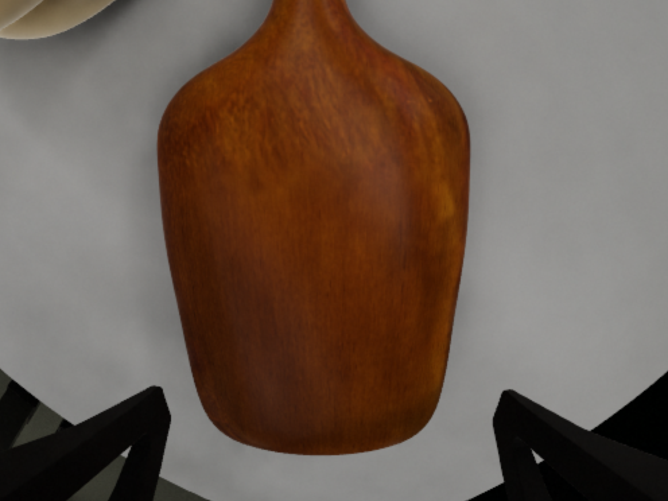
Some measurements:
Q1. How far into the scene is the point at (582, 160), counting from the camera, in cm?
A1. 12.1 centimeters

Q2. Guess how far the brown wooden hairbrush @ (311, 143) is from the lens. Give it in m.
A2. 0.082 meters

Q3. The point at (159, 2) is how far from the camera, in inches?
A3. 3.8 inches

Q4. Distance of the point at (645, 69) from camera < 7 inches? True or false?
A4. true

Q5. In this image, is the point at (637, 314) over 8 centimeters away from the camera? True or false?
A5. true

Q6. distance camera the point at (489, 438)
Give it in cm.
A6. 20.0 centimeters

